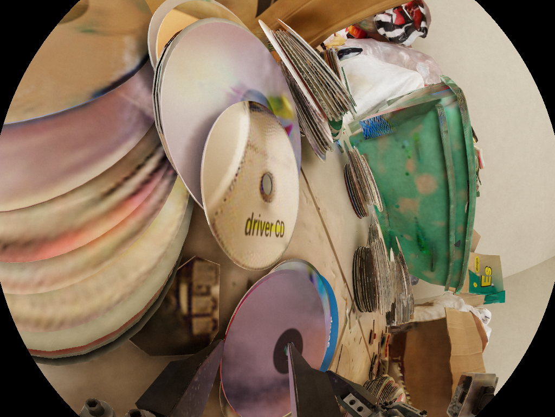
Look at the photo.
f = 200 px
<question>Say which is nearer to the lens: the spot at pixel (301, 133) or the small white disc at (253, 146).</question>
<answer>The small white disc at (253, 146)</answer>
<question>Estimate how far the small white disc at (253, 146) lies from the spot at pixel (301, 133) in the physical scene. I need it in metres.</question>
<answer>0.166 metres</answer>
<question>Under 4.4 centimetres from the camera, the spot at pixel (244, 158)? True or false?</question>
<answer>False</answer>
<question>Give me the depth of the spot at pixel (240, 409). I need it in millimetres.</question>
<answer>72 millimetres</answer>
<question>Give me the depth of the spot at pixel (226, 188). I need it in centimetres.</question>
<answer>6.7 centimetres</answer>
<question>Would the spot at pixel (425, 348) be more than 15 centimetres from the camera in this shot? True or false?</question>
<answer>True</answer>
